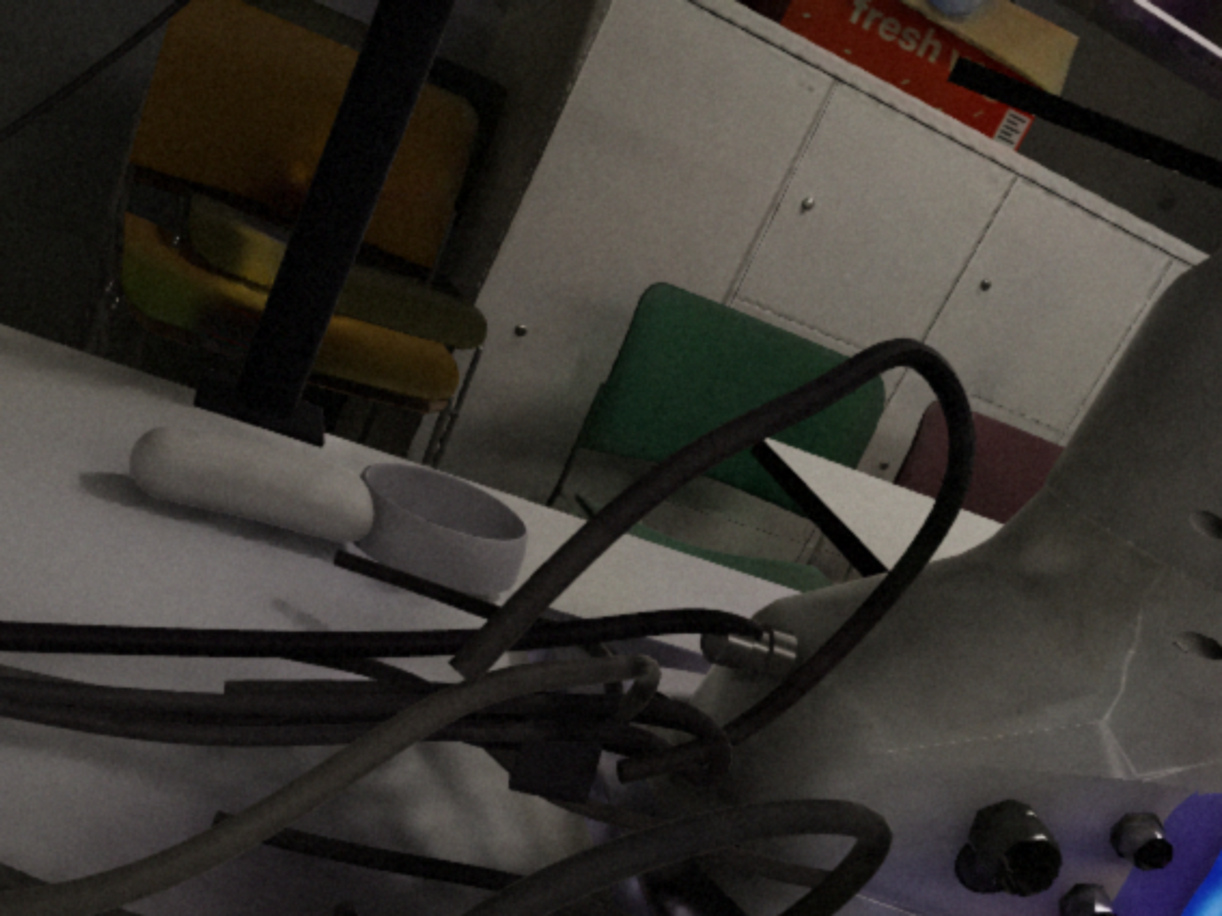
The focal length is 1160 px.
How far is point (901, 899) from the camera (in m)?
0.376
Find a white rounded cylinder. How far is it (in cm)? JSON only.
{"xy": [337, 498], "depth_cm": 50.0}
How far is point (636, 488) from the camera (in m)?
0.237
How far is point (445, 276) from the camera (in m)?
1.971
